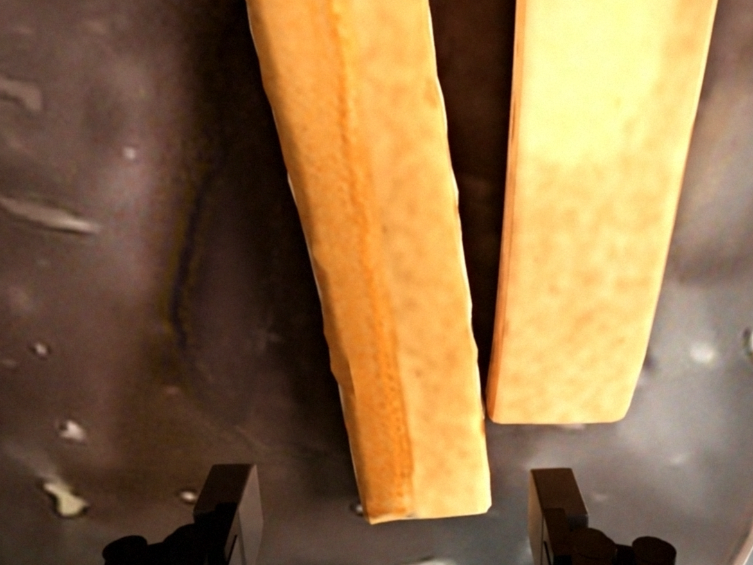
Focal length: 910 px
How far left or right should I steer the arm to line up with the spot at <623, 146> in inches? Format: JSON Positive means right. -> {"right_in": 1.9}
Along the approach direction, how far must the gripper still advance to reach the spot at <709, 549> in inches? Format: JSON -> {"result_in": 3.0}
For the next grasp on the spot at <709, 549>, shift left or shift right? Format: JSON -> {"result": "right"}
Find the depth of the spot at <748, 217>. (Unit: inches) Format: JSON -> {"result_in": 8.8}
